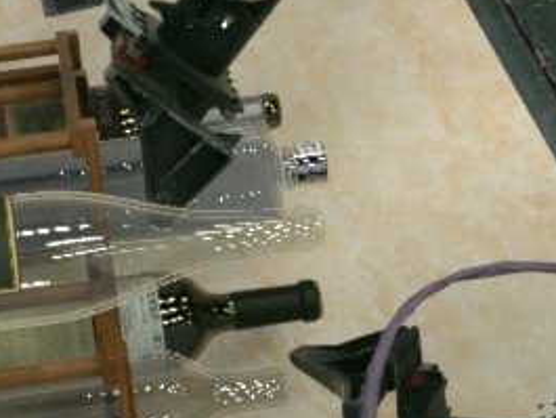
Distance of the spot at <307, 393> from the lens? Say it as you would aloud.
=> One hundred twenty centimetres.
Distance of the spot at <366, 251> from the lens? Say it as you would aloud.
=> One hundred twenty-five centimetres.
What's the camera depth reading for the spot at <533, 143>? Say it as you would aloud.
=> One hundred thirty centimetres.
